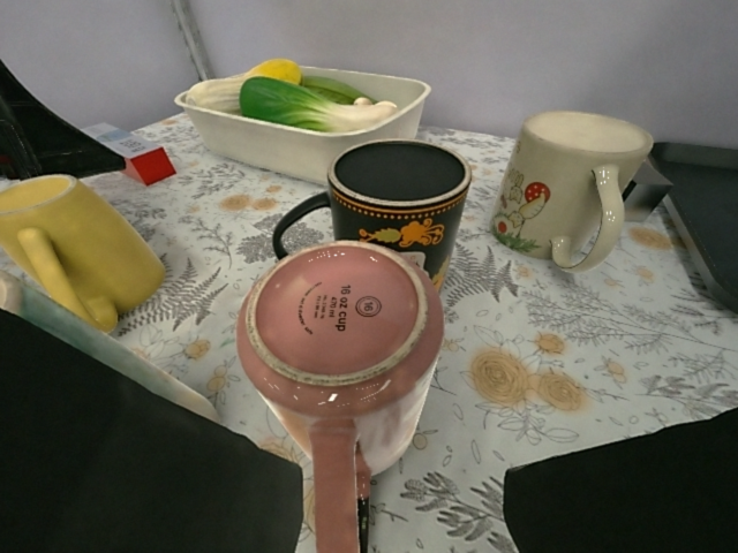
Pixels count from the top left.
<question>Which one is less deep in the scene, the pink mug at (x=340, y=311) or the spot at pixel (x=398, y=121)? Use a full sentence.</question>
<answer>From the camera's viewpoint, the closer of the pink mug at (x=340, y=311) and the spot at pixel (x=398, y=121) is the pink mug at (x=340, y=311).</answer>
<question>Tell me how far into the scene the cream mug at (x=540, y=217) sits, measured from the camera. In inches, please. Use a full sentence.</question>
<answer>The camera's distance to the cream mug at (x=540, y=217) comes out to 10.6 inches.</answer>
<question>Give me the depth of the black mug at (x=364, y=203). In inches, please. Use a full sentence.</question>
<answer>From where the picture was taken, the black mug at (x=364, y=203) is about 7.0 inches away.</answer>
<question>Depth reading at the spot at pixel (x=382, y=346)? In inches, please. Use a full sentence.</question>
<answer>The distance from the camera to the spot at pixel (x=382, y=346) is 4.2 inches.</answer>
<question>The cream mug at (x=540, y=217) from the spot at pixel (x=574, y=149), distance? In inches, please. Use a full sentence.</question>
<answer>The 3D distance between the cream mug at (x=540, y=217) and the spot at pixel (x=574, y=149) comes to 2.5 inches.</answer>
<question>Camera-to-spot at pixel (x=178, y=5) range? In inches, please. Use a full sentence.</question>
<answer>From the lens, the spot at pixel (x=178, y=5) is about 23.7 inches away.</answer>
